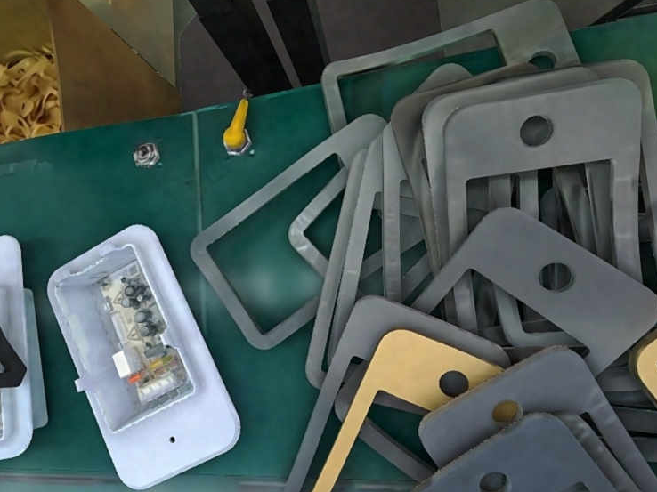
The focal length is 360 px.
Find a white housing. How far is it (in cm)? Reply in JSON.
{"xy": [137, 346], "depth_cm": 28.4}
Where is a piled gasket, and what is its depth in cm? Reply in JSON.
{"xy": [392, 279], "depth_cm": 24.3}
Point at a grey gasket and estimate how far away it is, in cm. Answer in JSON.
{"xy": [575, 109], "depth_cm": 19.2}
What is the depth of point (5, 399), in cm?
27.7
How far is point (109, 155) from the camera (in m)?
0.323
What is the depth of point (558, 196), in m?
0.231
